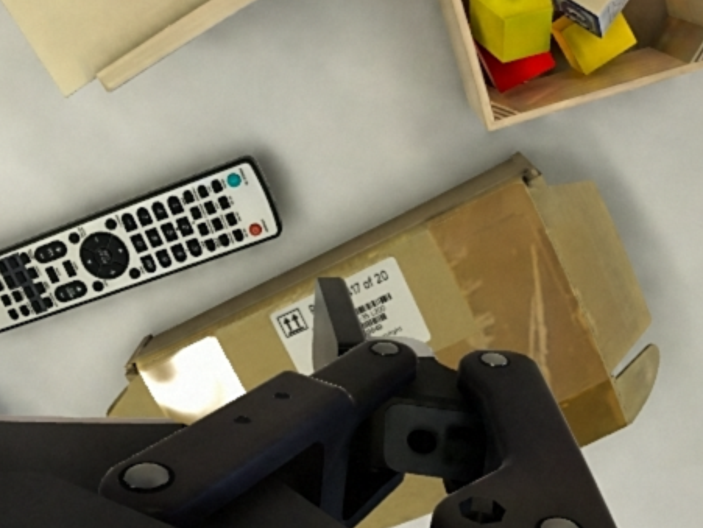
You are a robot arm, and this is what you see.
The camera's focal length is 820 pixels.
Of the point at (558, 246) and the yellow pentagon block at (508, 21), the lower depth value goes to the yellow pentagon block at (508, 21).
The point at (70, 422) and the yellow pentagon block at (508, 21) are 30.6cm apart.
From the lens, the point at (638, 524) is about 57.4cm away.
